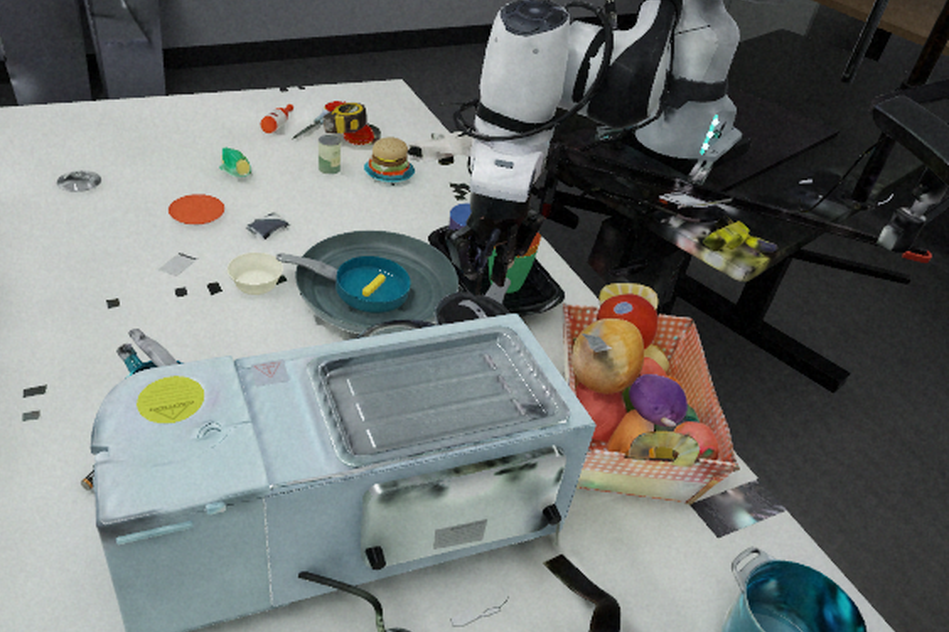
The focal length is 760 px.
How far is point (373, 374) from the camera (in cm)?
77.1
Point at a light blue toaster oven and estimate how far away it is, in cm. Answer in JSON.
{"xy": [236, 536], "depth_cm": 65.7}
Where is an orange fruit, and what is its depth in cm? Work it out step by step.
Position in the image: (607, 341)
Opposite edges: (607, 318), (607, 393)
Size in the image = 393 - 318 = 75 px
Physical size: about 8.9 cm
Depth = focal length * physical size / size in the image = 760 * 8.9 / 75 = 90.2 cm
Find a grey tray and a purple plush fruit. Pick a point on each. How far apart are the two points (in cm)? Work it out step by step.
Grey tray: pixel (422, 410), depth: about 73.8 cm
Purple plush fruit: pixel (654, 407), depth: about 88.4 cm
Gap across the image: about 27.3 cm
Depth gap = 88.4 - 73.8 = 14.6 cm
Total distance = sqrt(gap across the image^2 + depth gap^2) = sqrt(27.3^2 + 14.6^2) = 31.0 cm
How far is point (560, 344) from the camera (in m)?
1.136
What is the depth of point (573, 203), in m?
1.464
